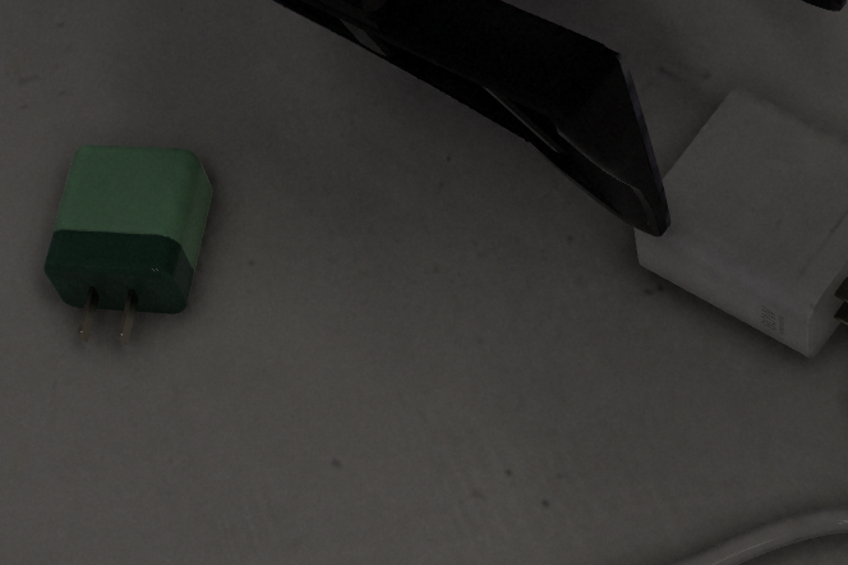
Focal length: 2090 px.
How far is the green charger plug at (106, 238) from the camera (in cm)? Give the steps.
True span ≈ 4.5 cm
Edge pixels: (53, 227), (197, 259)
Apparent span = √((197 − 53)² + (259 − 227)²) = 148 px
Depth = focal length × true span / apparent span = 2090 × 4.5 / 148 = 63.5 cm
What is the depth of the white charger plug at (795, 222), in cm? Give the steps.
True span ≈ 5.7 cm
Edge pixels: (742, 320), (842, 137)
Apparent span = √((842 − 742)² + (320 − 137)²) = 209 px
Depth = focal length × true span / apparent span = 2090 × 5.7 / 209 = 57.0 cm
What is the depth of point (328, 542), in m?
0.583
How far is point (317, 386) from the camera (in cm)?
61.0
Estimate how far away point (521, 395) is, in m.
0.593
